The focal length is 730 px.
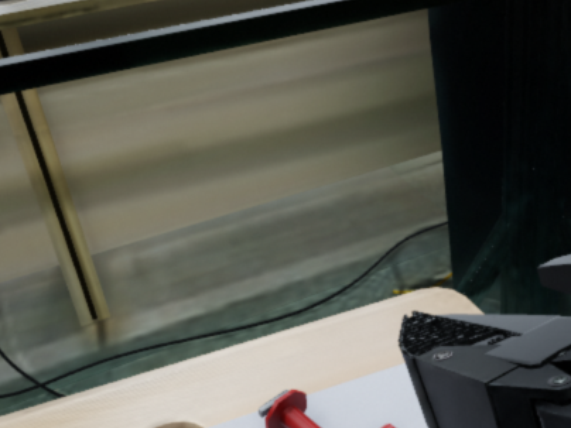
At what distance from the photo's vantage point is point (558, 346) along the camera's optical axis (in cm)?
17.5

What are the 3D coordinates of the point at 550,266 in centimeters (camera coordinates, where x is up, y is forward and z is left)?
(-2.0, 26.9, -10.0)

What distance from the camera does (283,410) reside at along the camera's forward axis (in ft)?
1.37

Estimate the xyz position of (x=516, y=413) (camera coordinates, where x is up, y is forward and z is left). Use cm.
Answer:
(-4.7, 16.9, -5.5)

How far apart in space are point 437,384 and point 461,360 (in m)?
0.01

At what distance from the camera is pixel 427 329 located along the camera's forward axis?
222 mm

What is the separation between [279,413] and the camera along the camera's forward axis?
0.42 metres

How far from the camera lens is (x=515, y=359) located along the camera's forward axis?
0.18 meters

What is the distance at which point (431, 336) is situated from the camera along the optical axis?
0.709ft

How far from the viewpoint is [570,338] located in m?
0.18

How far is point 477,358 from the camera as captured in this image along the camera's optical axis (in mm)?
188

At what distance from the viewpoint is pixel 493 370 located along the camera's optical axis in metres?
0.18

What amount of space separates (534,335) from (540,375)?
0.071 feet

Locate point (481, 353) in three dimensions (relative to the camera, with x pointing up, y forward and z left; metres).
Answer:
(-0.037, 0.190, -0.052)

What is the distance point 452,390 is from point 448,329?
2.8cm
